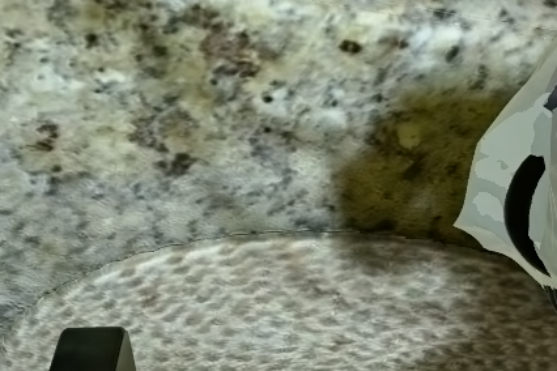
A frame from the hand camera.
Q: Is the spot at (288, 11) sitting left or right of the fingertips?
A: left
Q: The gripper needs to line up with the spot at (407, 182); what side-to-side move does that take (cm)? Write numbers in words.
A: right by three centimetres
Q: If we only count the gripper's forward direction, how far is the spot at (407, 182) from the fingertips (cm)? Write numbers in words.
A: nineteen centimetres
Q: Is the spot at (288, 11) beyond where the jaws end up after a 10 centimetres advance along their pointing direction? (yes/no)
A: yes
